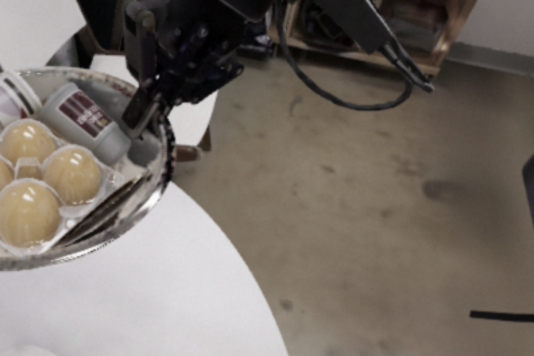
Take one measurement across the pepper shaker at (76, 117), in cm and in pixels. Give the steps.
Physical size: about 7.3 cm
Opposite edges: (50, 97), (124, 154)
Size in the image = sqrt((124 - 50)^2 + (154 - 97)^2) = 93 px
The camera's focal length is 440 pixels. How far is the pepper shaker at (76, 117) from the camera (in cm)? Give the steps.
Depth = focal length * physical size / size in the image = 440 * 7.3 / 93 = 34.5 cm
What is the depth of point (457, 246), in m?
1.512
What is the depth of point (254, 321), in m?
0.504
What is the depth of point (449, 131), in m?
1.932
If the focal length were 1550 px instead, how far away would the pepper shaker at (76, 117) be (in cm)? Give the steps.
Depth = focal length * physical size / size in the image = 1550 * 7.3 / 93 = 121.7 cm
